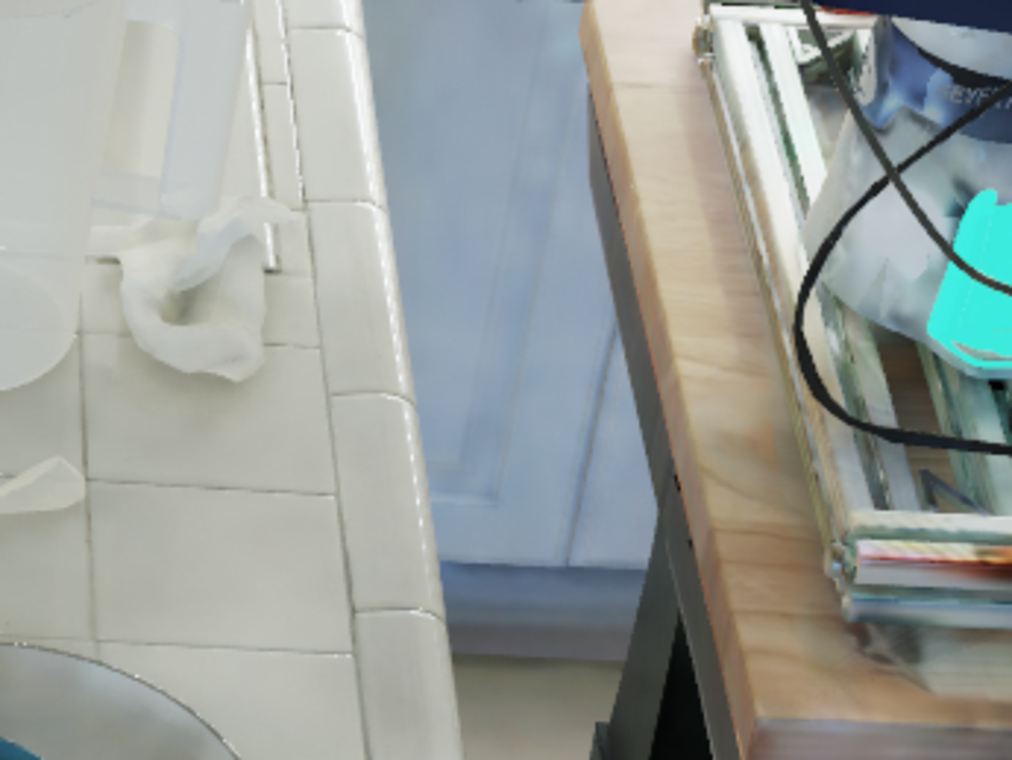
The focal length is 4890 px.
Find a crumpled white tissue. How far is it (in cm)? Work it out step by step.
Location: (186, 300)
Endpoints: (99, 256), (263, 292)
Apparent span = sqrt((263 - 99)^2 + (292 - 256)^2) = 168 px
True span ≈ 7.9 cm
Depth = focal length * true span / apparent span = 4890 * 7.9 / 168 = 229.9 cm
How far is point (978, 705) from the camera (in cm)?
216.7
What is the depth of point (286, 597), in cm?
212.0
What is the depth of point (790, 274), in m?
2.353
